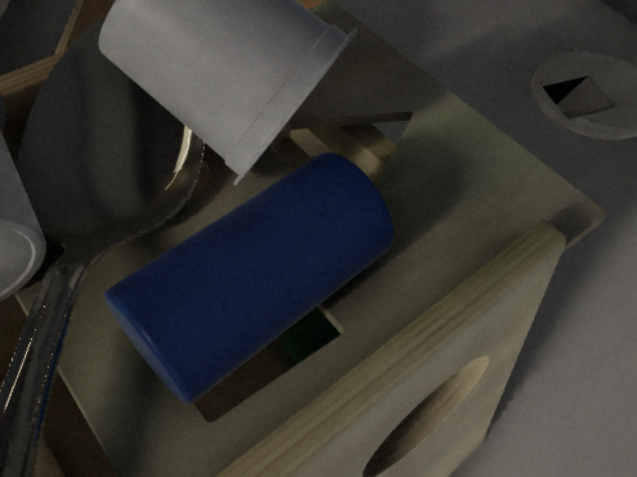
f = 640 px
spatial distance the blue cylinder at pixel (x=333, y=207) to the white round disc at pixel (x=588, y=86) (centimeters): 31.9
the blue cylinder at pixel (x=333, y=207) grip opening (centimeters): 2.8
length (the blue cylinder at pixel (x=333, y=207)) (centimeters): 5.8
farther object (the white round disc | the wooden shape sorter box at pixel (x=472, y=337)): white round disc
